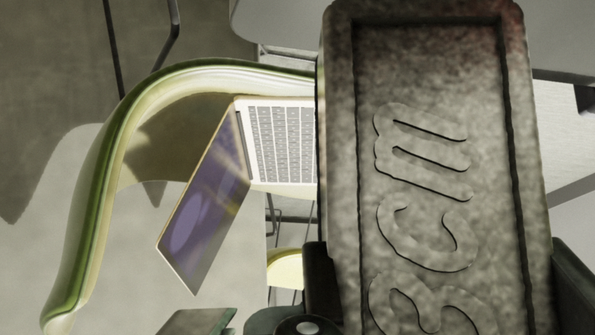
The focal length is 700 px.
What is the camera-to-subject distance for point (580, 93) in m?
0.346

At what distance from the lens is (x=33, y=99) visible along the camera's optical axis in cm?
119.3

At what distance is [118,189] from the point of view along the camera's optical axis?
108.8cm

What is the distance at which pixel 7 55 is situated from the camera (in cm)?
120.1

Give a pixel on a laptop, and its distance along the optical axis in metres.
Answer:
(236, 160), 0.995 metres

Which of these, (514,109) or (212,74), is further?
(212,74)

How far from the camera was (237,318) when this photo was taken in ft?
3.920

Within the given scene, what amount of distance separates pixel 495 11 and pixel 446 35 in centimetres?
1.4

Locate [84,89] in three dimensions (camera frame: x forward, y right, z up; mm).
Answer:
(1231, -376, 137)

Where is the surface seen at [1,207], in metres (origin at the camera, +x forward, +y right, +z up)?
(1.116, -0.474, -0.064)

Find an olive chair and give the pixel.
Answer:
(196, 98)

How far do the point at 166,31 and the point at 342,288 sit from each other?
1239 mm

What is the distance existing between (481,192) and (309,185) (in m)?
0.990

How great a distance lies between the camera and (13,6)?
1234 millimetres

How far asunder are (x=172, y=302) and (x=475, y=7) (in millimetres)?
1056

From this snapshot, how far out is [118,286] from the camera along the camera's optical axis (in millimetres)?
1141

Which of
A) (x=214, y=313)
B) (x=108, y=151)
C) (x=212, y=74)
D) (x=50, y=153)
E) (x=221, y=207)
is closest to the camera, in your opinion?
(x=214, y=313)

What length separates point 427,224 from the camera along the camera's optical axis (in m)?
0.158

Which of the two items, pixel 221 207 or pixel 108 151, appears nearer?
pixel 108 151
